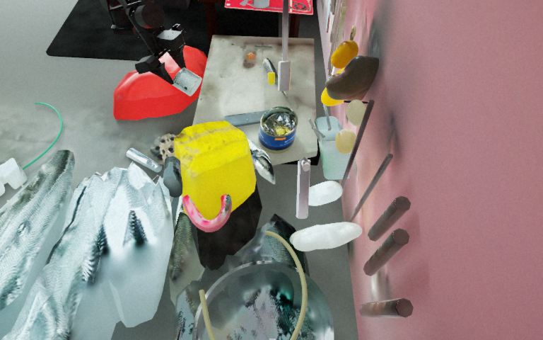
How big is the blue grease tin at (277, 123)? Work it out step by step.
Physical size ≈ 12.4 cm
Opposite edges: (273, 153), (281, 106)
Apparent size = √((281 − 273)² + (153 − 106)²) = 48 px
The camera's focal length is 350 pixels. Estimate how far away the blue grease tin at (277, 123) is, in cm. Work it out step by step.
Depth = focal length × physical size ÷ apparent size = 350 × 12.4 ÷ 48 = 90.4 cm
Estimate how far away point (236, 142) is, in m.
0.871
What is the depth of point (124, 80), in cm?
117.9
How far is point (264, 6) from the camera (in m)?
1.204
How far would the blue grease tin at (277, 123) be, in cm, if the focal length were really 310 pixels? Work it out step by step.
Depth = focal length × physical size ÷ apparent size = 310 × 12.4 ÷ 48 = 80.1 cm
